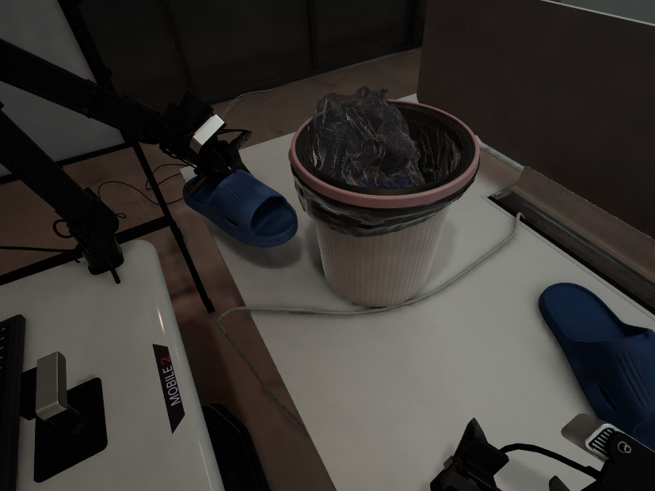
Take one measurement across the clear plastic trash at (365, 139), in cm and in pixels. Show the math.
True size ≈ 12.5 cm
Edges: (313, 148), (408, 133)
Size in pixels = √((408 - 313)² + (148 - 133)²) = 96 px
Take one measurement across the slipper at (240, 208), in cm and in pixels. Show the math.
True size ≈ 10.7 cm
Edges: (225, 232), (259, 180)
Size in pixels = √((259 - 225)² + (232 - 180)²) = 62 px
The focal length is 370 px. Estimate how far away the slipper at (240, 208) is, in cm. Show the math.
Distance = focal length × true size / size in pixels = 370 × 10.7 / 62 = 63.9 cm
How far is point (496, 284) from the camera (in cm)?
64.2
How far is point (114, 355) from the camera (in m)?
0.577
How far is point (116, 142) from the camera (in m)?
1.164
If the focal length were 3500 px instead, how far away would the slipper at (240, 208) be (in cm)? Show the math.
Distance = focal length × true size / size in pixels = 3500 × 10.7 / 62 = 604.0 cm
